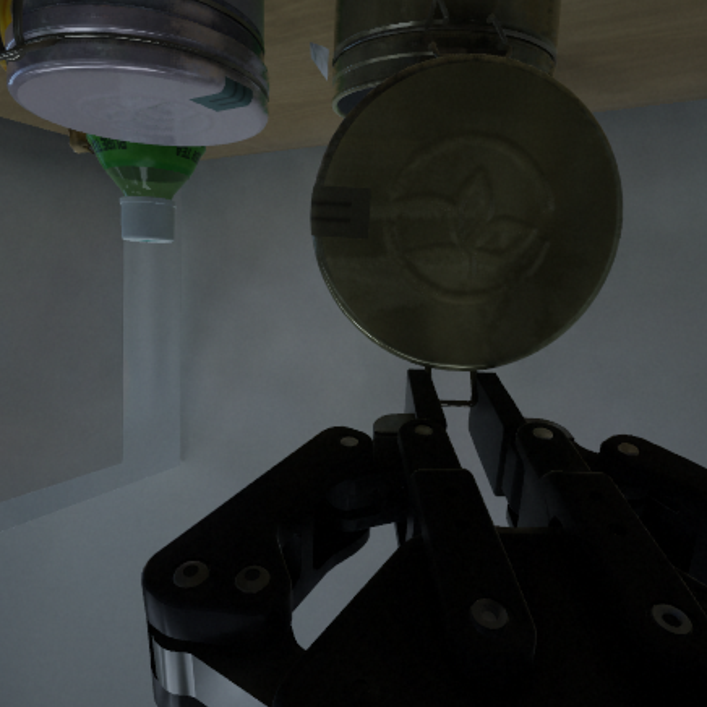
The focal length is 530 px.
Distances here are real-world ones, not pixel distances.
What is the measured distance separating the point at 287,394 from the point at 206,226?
1.311 feet

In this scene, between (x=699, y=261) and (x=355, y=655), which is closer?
(x=355, y=655)

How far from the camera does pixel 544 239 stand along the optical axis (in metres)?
0.153

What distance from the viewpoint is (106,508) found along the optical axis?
1.356m

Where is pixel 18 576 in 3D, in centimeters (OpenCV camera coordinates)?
(-95.3, 62.8, 157.1)

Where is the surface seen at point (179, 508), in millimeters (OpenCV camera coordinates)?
(-392, 344, 1230)

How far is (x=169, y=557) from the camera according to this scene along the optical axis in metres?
0.090

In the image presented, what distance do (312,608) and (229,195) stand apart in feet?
2.753

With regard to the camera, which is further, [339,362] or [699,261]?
[339,362]

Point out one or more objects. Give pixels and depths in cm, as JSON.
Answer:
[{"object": "metal canister", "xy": [459, 193], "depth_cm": 15.0}, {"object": "pale pink canister", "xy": [175, 54], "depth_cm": 16.1}]

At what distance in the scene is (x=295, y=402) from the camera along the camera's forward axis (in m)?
1.047

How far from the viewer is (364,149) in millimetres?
147

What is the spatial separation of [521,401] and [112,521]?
105.0 centimetres

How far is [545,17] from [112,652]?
1.630 meters

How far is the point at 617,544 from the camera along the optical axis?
0.089 m

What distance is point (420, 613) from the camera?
0.084m

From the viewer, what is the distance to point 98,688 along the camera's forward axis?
1432mm

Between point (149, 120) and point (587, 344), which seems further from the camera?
point (587, 344)
